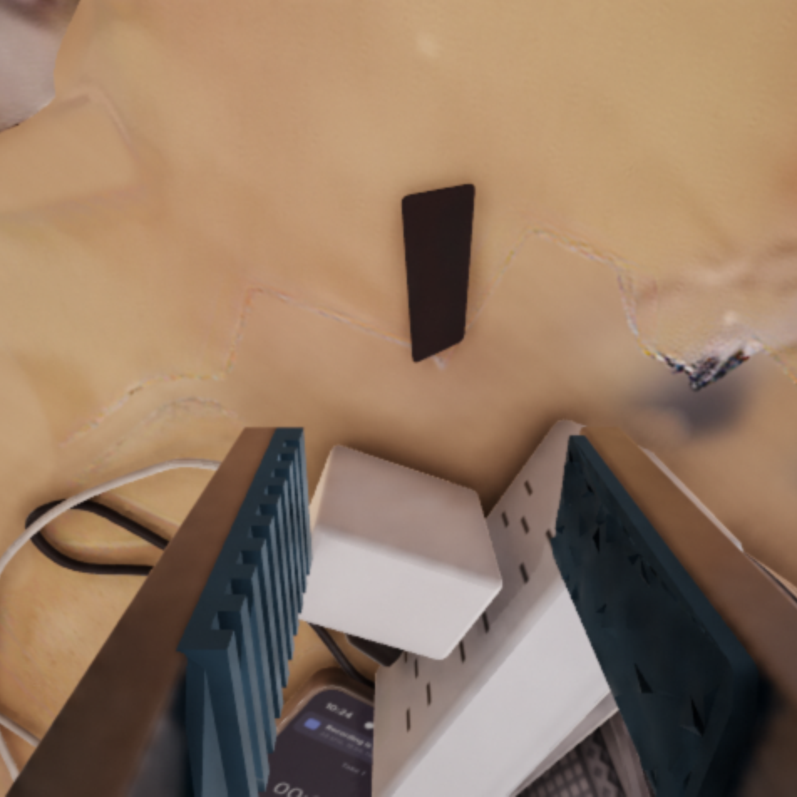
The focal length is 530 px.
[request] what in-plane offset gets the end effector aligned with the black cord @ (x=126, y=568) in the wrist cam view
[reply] Left 10 centimetres; down 8 centimetres.
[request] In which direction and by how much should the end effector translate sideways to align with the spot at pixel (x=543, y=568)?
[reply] Right 3 centimetres.
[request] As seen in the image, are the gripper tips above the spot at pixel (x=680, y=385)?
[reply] No.
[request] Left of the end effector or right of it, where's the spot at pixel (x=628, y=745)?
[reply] Right.
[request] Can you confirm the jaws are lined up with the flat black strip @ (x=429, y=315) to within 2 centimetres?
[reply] Yes.
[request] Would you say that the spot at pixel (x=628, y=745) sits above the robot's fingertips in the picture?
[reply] No.
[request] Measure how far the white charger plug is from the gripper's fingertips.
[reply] 7 centimetres.
